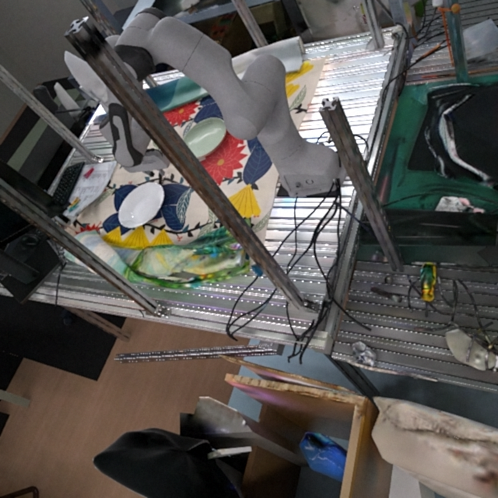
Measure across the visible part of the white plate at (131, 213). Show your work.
Actual size ~ 20.1 cm
Edges: (122, 224), (161, 185)
Size in pixels = sqrt((161 - 122)**2 + (224 - 185)**2) = 55 px
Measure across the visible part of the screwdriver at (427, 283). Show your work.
Actual size ~ 9.8 cm
Edges: (427, 263), (427, 301)
Size in pixels = 301 - 263 = 38 px
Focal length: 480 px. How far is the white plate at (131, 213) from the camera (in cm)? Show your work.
Depth = focal length * actual size / size in pixels = 480 * 20.1 / 55 = 175.4 cm
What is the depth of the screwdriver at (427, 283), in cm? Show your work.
Depth = focal length * actual size / size in pixels = 480 * 9.8 / 38 = 123.8 cm
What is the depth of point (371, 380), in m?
1.840
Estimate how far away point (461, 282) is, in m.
1.137
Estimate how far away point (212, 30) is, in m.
2.966
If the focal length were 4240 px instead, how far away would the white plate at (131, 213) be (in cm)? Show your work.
Depth = focal length * actual size / size in pixels = 4240 * 20.1 / 55 = 1549.5 cm
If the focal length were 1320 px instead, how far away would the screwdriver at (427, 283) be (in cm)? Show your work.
Depth = focal length * actual size / size in pixels = 1320 * 9.8 / 38 = 340.4 cm
